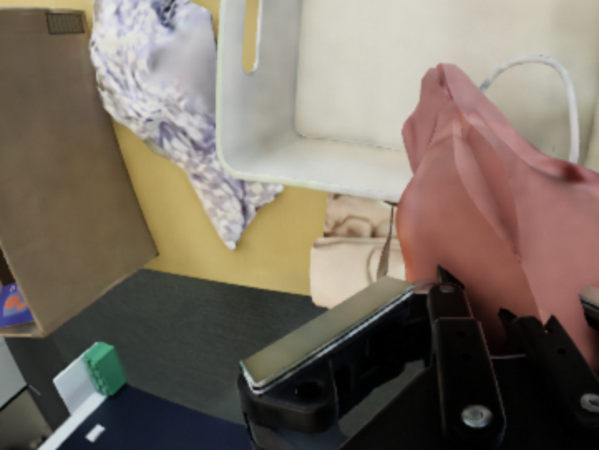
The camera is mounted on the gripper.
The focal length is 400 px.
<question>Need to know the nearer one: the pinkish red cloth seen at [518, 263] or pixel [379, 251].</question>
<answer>The pinkish red cloth seen at [518, 263]</answer>
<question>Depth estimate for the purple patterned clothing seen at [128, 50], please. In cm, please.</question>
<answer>~49.3 cm</answer>
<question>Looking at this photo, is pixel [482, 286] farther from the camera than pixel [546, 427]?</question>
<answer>Yep</answer>
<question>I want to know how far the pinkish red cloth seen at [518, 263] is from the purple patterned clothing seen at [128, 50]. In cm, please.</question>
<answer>~56.0 cm</answer>
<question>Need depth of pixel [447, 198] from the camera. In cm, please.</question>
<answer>~13.1 cm</answer>
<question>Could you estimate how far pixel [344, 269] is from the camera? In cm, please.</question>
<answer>~43.6 cm</answer>
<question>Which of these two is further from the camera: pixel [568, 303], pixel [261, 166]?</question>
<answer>Pixel [261, 166]</answer>
